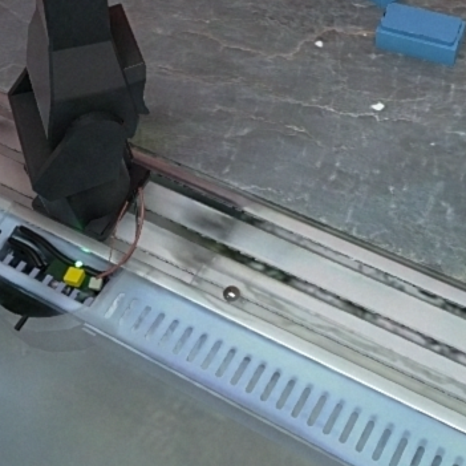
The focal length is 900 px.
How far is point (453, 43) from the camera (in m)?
0.686
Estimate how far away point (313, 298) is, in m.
0.596
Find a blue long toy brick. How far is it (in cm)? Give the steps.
Location: (392, 32)
Endpoints: (379, 23), (461, 43)
Span in the image = √((461 - 379)² + (43 - 23)²) = 84 px
True span ≈ 6.5 cm
Depth = focal length × true span / span in the image = 900 × 6.5 / 84 = 69.6 cm
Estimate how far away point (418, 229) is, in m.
0.620
